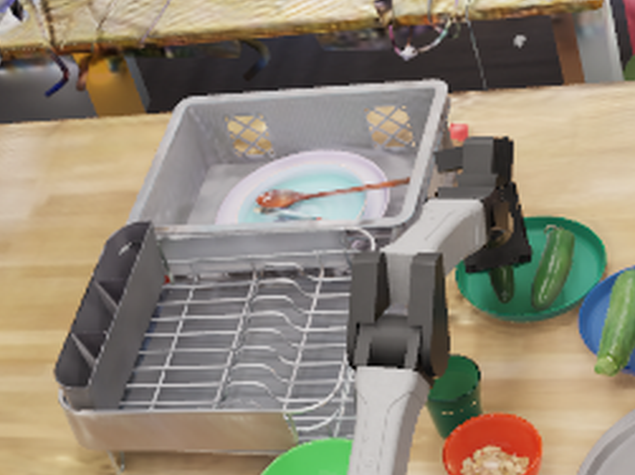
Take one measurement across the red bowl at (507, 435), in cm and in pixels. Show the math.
True span: about 10.7 cm
Edges: (443, 458), (540, 458)
Span in pixels = 540 - 443 = 97 px
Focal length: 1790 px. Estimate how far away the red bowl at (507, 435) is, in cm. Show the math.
Depth = focal length * true span / span in pixels = 1790 * 10.7 / 97 = 197.5 cm
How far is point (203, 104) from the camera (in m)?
2.57
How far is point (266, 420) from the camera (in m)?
2.06
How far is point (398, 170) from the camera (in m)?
2.49
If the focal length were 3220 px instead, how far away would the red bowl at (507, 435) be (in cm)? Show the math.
Depth = focal length * true span / span in pixels = 3220 * 10.7 / 97 = 355.2 cm
